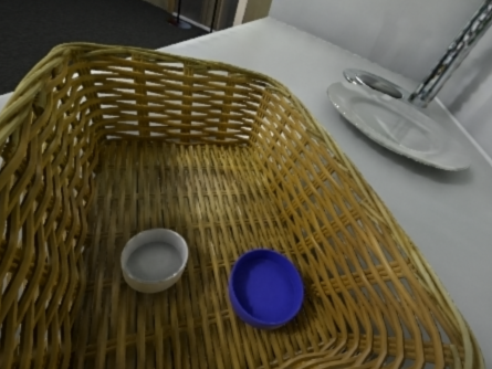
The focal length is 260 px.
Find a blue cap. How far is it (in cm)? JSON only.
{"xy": [275, 282], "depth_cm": 14.5}
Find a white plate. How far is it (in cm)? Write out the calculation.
Pixel: (398, 137)
Edges: (327, 91), (469, 162)
Size in the image = √((469 - 327)² + (162 - 91)²) = 159 px
Real size ≈ 22.5 cm
Depth = focal length · real size / size in the image = 260 · 22.5 / 159 = 36.8 cm
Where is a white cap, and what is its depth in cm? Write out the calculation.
Pixel: (157, 254)
Edges: (154, 228), (154, 292)
Size in the image = 292 - 228 = 64 px
Real size ≈ 3.1 cm
Depth = focal length · real size / size in the image = 260 · 3.1 / 64 = 12.6 cm
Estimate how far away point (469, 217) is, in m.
0.292
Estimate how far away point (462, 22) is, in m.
0.748
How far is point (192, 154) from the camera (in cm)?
20.8
